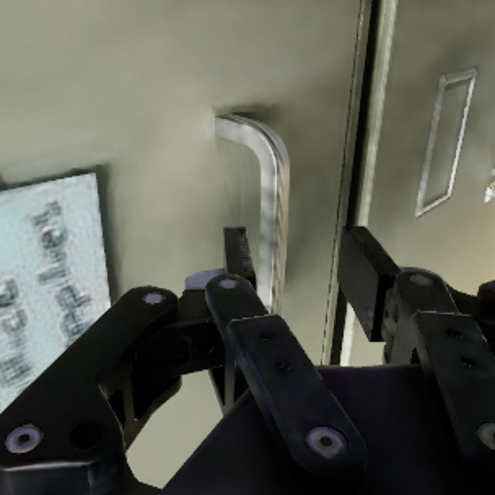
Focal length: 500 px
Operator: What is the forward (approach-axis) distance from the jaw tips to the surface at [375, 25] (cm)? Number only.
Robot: 11.0
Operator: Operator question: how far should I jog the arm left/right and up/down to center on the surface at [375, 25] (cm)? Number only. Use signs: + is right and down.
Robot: +5.4, -7.0
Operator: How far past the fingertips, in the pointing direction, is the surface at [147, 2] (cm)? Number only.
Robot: 1.6
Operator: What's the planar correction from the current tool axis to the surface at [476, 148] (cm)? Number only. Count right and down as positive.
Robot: +17.4, +1.5
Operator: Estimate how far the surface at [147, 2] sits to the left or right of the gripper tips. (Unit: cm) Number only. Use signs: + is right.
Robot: -4.7
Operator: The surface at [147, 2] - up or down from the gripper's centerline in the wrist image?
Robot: up
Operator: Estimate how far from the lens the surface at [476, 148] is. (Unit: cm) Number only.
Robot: 37.0
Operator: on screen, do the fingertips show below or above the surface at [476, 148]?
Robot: below
